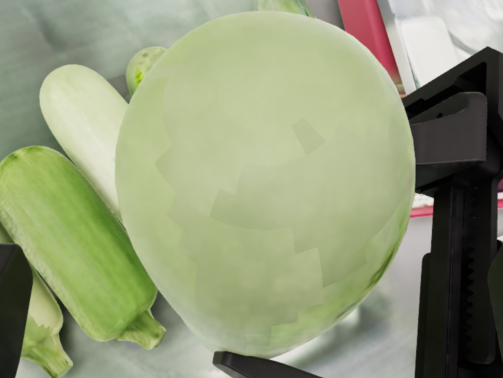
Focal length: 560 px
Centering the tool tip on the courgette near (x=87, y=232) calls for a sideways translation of 127 mm to the left.
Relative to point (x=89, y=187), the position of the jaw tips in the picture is lower.
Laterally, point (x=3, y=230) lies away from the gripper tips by 197 mm to the left.
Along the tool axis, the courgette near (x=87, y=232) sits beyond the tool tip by 215 mm.
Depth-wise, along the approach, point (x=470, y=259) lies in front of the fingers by 70 mm.
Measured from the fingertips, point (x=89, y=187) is 378 mm away.
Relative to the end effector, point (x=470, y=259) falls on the right.
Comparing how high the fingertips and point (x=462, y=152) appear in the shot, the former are lower.
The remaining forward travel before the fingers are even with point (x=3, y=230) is 225 mm.
